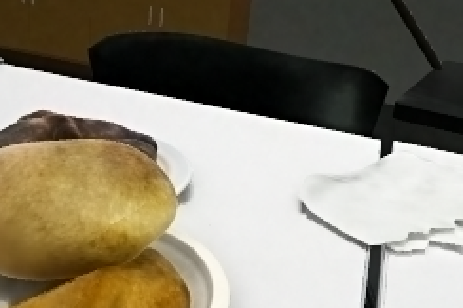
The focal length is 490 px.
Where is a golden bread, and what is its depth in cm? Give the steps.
Position in the image: (74, 183)
Endpoints: (54, 140), (66, 277)
Size in the image = sqrt((66 - 54)**2 + (277 - 140)**2) = 138 px
Actual size ~ 6.4 cm
Distance from the camera = focal length * actual size / size in the image = 490 * 6.4 / 138 = 22.7 cm
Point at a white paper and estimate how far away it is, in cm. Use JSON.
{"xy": [444, 200], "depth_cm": 41.3}
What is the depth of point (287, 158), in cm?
48.7
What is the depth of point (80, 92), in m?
0.622
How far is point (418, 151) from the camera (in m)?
0.570
